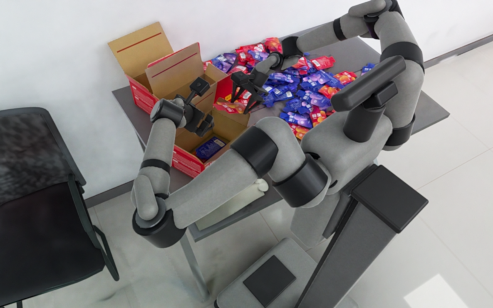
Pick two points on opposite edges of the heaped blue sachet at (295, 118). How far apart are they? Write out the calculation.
Physical size ≈ 13.4 cm
Edge pixels: (280, 115), (312, 123)
Size in pixels = sqrt((312 - 280)^2 + (123 - 115)^2) = 33 px
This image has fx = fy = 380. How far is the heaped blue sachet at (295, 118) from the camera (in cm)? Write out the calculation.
Depth = focal length * physical size / size in pixels = 380 * 13.4 / 33 = 154.3 cm
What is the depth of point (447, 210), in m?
2.218
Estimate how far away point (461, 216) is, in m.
2.196
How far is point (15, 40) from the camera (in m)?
1.265
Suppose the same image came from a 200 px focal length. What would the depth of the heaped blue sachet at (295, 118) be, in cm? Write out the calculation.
Depth = focal length * physical size / size in pixels = 200 * 13.4 / 33 = 81.2 cm
